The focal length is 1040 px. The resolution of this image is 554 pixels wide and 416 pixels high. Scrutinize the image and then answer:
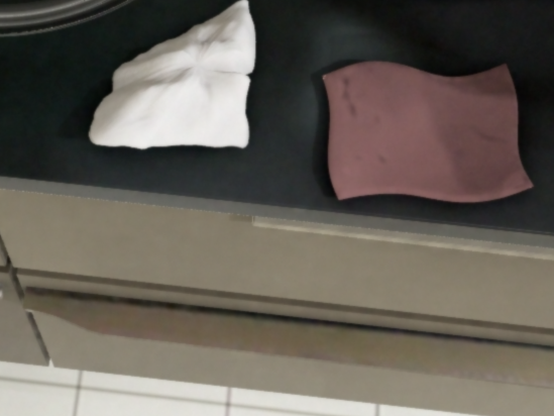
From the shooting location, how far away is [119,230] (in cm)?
73.2

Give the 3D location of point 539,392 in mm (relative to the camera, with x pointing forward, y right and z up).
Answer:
(1154, 280, -196)

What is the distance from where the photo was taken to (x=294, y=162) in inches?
24.55

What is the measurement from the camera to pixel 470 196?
0.619 m

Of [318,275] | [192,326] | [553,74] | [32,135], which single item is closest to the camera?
[32,135]

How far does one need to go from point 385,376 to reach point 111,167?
614 millimetres

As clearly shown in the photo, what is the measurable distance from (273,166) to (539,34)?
7.74 inches

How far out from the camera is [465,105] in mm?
642

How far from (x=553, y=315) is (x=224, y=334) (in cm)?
27.3

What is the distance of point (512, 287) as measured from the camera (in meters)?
0.787

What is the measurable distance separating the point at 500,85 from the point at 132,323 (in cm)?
41.1

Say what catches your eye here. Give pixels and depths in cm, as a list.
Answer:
- pink sponge cloth (473, 148): 63.4 cm
- white paper towel (219, 49): 61.0 cm

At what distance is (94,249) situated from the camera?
0.782 meters

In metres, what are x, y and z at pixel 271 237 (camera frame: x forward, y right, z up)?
(0.720, -0.004, -0.020)

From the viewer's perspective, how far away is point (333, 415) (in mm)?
1431

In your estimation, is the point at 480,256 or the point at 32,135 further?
the point at 480,256

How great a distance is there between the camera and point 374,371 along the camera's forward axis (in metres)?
1.125

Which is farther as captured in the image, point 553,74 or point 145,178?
point 553,74
